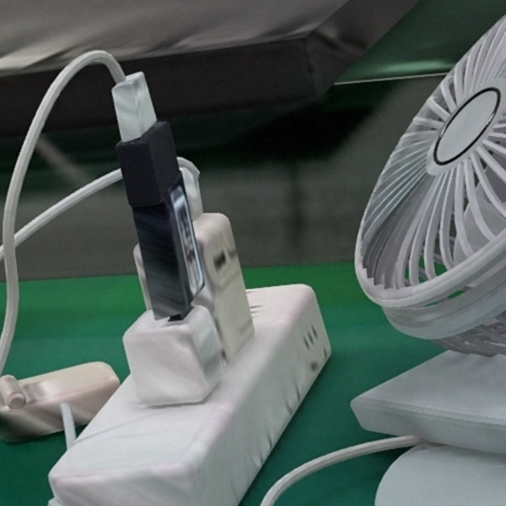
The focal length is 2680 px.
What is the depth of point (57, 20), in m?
1.70
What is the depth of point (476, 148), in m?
0.93
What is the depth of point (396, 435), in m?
0.96
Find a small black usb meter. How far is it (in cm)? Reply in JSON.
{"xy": [156, 149], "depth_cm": 94.2}
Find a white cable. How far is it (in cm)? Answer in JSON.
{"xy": [4, 340], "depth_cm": 91.6}
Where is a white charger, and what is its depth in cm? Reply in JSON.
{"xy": [169, 374], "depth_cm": 95.8}
